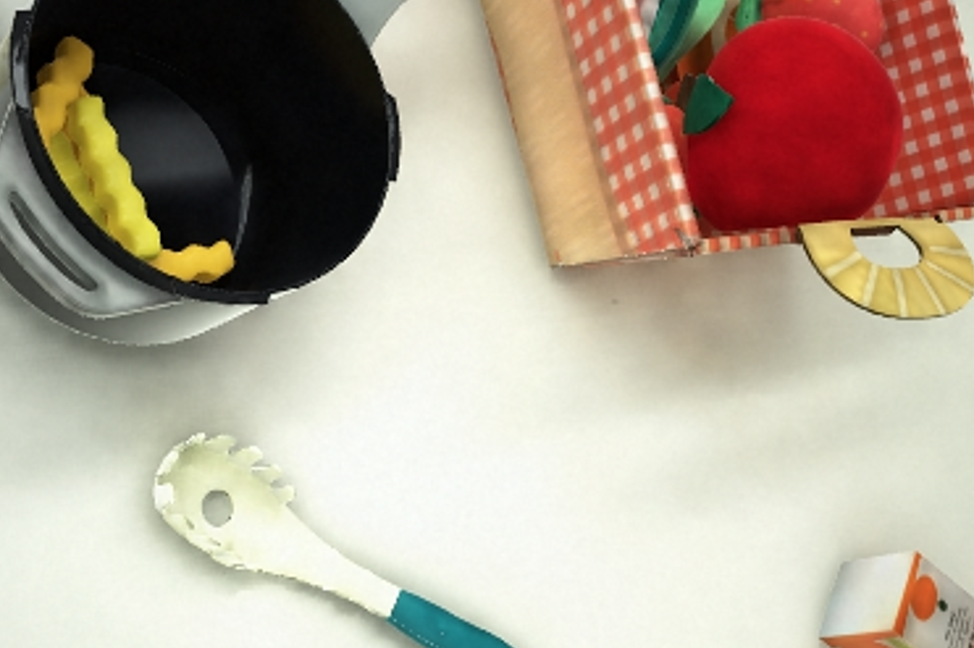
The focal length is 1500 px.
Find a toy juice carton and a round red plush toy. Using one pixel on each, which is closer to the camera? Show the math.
Toy juice carton: pixel (875, 615), depth ≈ 60.6 cm
Round red plush toy: pixel (823, 108), depth ≈ 52.5 cm
Depths: 52.5 < 60.6
Closer to the camera: round red plush toy
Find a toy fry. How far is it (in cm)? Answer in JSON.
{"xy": [98, 132], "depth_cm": 46.8}
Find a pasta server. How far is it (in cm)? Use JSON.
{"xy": [266, 533], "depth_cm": 49.4}
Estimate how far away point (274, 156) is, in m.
0.510
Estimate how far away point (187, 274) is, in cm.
48.6
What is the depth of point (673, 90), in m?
0.600
